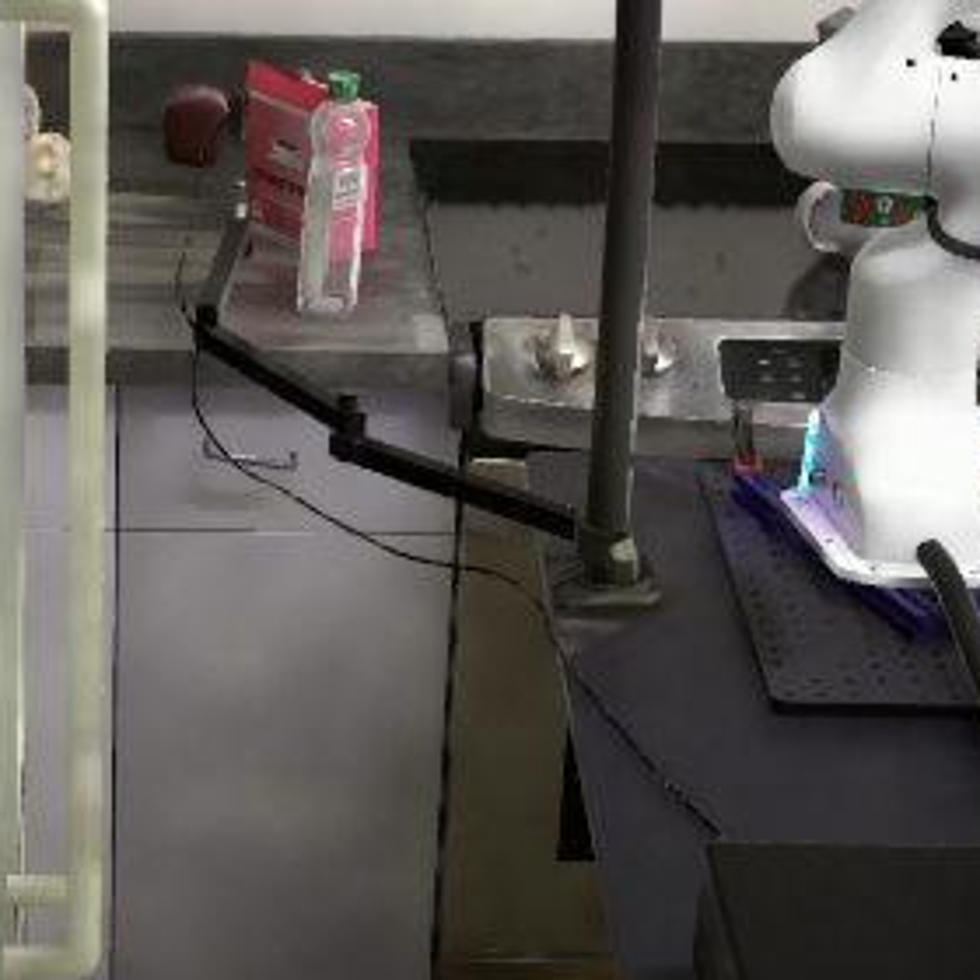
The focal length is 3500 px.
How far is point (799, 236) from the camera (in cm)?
343.1
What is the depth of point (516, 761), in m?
3.40
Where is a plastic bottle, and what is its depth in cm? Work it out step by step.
Pixel: (334, 222)
Opposite edges: (325, 318), (342, 105)
Apparent size = √((342 - 325)² + (318 - 105)²) = 214 px
Actual size ≈ 20.4 cm
Depth = focal length × actual size / apparent size = 3500 × 20.4 / 214 = 333.6 cm
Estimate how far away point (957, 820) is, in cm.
251.4
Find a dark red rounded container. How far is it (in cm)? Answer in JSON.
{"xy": [208, 106], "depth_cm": 364.9}
